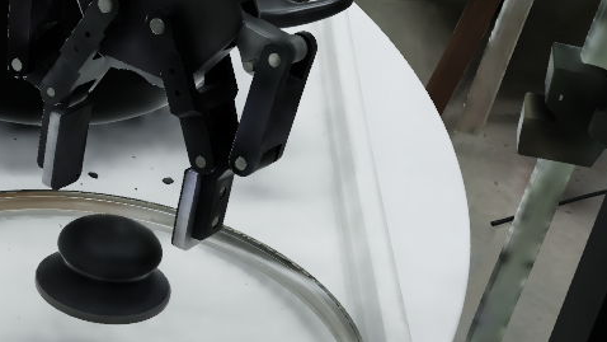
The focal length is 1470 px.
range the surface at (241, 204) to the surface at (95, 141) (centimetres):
9.2
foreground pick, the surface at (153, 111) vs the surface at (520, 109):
surface at (153, 111)
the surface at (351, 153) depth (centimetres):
82.9
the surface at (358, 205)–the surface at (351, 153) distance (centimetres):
5.1
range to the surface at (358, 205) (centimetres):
78.7
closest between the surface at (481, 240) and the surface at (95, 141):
surface at (95, 141)
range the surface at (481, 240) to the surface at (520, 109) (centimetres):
40.6
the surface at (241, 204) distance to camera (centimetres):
80.1
